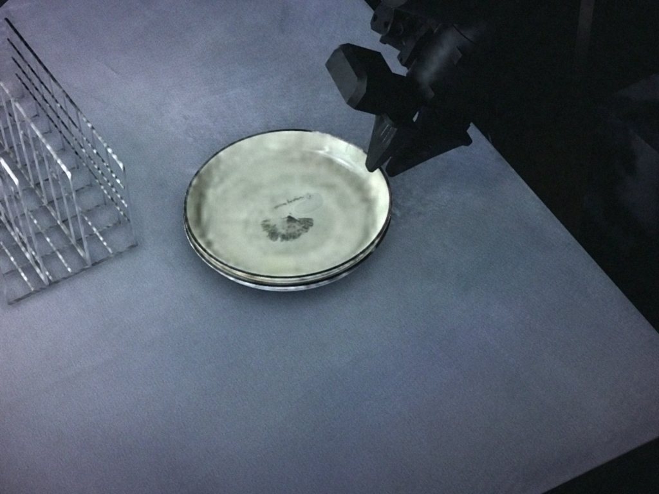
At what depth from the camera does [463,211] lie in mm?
1310

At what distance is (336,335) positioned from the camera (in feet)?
4.00

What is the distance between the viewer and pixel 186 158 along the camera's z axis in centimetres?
136.6

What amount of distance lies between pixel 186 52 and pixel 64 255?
284 mm

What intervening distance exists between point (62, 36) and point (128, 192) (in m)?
0.32

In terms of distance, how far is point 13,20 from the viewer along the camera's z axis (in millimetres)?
1510

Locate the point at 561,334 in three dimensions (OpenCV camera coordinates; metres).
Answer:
(0.190, 0.072, 1.213)

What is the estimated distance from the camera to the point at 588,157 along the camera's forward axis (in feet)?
6.81

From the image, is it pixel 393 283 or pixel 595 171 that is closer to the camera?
pixel 393 283

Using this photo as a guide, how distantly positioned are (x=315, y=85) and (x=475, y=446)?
44.3 centimetres

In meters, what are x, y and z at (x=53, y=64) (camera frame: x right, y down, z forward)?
(-0.273, -0.181, 1.462)

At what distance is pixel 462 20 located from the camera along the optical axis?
45.46 inches

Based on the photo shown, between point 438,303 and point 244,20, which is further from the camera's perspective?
point 244,20

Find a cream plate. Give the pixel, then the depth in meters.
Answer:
[290, 224], 1.283 meters

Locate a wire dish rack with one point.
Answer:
(31, 260)

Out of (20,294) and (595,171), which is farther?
(595,171)

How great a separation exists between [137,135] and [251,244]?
194 millimetres

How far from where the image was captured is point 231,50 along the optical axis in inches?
57.81

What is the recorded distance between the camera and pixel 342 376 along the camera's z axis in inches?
46.86
